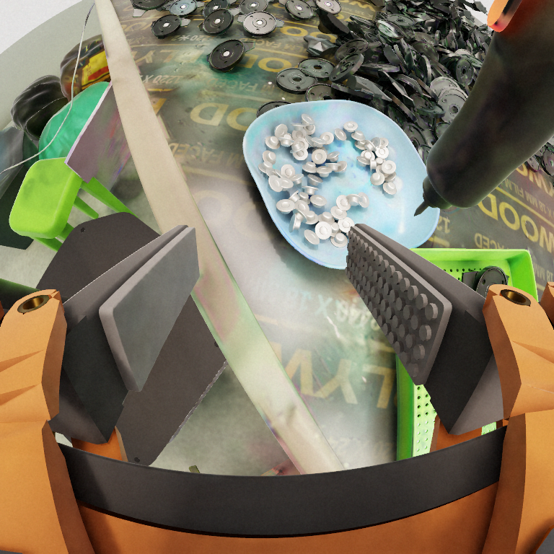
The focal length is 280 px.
The black disc at (288, 81) is more remote from the camera than the silver inserts at (299, 146) by 3.1 cm.
The distance of the black disc at (288, 81) from the lime stool at (39, 219) is about 66.3 cm.
From the camera's viewpoint, the closer of the spot at (371, 87) and the lime stool at (39, 219) is the spot at (371, 87).
The range from the camera to the spot at (150, 222) is 94.8 cm.
The Euclidean distance from the spot at (174, 472) to the silver inserts at (299, 146) measures 22.3 cm.
The distance from the camera to the spot at (207, 122) is 22.1 cm.
